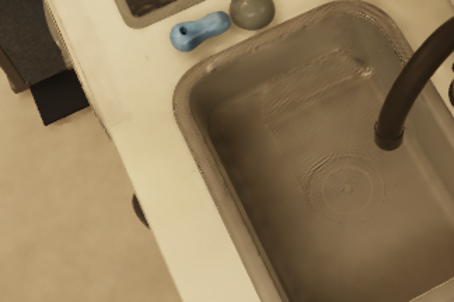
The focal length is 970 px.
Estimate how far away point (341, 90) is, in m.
0.783
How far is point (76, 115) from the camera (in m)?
1.473
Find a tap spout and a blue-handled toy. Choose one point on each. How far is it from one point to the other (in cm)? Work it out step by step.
Tap spout: pixel (400, 106), depth ≈ 56.6 cm
Blue-handled toy: pixel (244, 9), depth ≈ 73.3 cm
Gap across the image ≈ 12.3 cm
Depth gap = 73.3 - 56.6 = 16.7 cm
Distance = sqrt(gap across the image^2 + depth gap^2) = sqrt(12.3^2 + 16.7^2) = 20.7 cm
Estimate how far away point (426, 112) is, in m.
0.705
